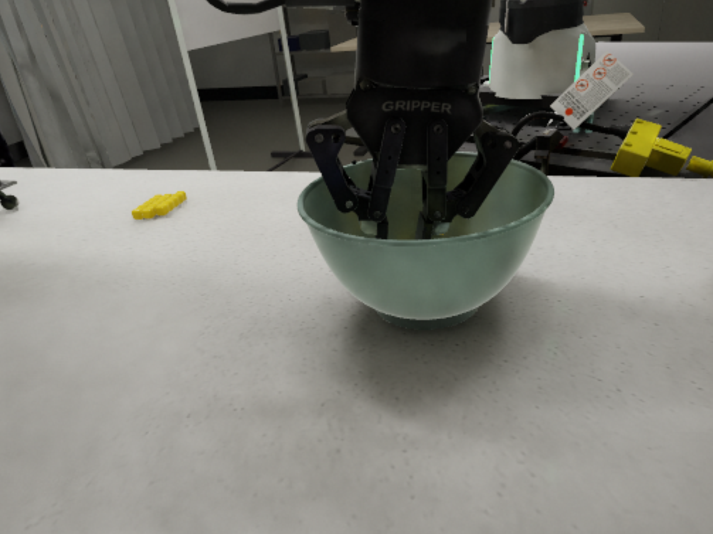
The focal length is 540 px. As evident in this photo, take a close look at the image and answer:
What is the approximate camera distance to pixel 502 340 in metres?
0.35

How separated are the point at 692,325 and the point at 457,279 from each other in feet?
0.54

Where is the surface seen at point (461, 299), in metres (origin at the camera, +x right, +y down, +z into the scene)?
(0.063, 0.020, 0.325)

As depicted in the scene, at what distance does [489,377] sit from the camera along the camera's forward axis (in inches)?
12.56

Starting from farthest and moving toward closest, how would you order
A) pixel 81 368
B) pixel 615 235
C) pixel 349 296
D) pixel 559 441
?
pixel 615 235 > pixel 349 296 > pixel 81 368 > pixel 559 441

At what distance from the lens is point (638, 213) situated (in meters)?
0.50

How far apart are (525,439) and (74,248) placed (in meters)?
0.48

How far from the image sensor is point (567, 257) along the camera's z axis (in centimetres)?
43.8

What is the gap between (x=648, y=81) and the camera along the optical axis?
1122mm

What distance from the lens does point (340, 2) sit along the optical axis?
0.30 m

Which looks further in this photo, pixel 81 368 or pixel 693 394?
pixel 81 368

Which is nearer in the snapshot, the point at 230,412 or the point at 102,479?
the point at 102,479

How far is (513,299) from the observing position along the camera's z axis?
0.39 meters

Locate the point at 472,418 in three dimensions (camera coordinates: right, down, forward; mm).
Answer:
(63, 82, 291)

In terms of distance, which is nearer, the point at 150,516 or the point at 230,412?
the point at 150,516

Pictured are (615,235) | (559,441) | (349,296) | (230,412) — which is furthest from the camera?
(615,235)

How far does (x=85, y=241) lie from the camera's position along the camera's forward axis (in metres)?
0.57

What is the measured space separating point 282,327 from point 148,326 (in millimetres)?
105

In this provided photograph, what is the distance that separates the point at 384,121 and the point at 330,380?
0.16m

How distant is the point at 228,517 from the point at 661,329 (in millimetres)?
280

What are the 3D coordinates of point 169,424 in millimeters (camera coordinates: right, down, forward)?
(-107, 90, 310)

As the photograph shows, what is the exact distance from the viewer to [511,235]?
30.2 centimetres

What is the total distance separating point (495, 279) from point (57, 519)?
10.26 inches
